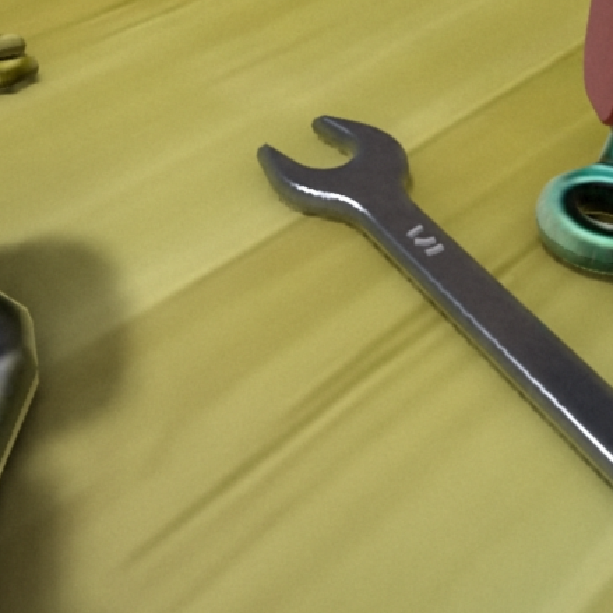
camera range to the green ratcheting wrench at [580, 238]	19.2 centimeters
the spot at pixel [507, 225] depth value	20.7 centimeters
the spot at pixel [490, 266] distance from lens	19.7 centimeters
